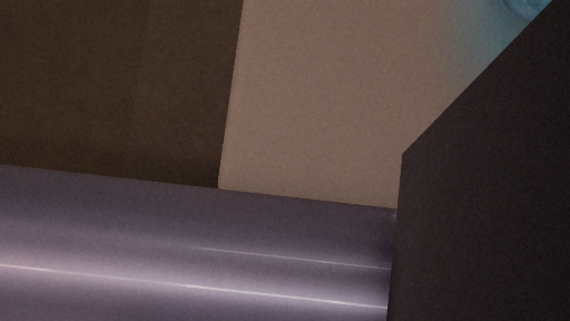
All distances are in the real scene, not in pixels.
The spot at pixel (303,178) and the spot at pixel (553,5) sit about 24.1cm from each other.
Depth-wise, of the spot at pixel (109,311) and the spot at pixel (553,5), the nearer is the spot at pixel (553,5).
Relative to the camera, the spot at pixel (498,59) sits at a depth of 20.2cm.
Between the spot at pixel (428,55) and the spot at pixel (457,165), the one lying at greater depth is the spot at pixel (428,55).
